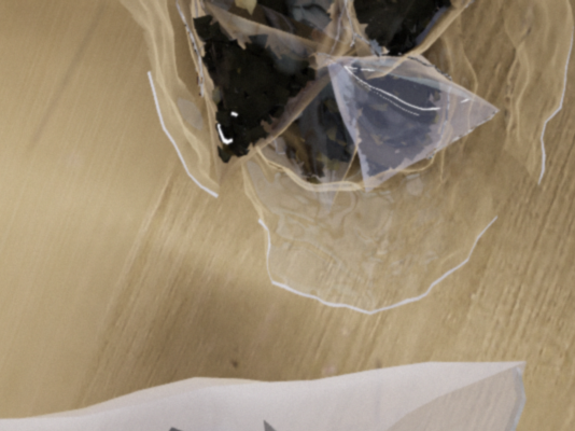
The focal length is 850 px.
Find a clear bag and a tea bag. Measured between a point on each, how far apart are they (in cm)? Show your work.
Clear bag: at (341, 247), depth ≈ 25.3 cm
Tea bag: at (400, 106), depth ≈ 25.8 cm
Difference in the image plane ≈ 4.7 cm
Depth difference = 25.8 - 25.3 = 0.5 cm
Straight-line distance = √(difference in the image plane² + depth difference²) = √(4.7² + 0.5²) = 4.7 cm
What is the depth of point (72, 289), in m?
0.290
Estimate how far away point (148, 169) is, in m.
0.293
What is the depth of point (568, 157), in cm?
29.0
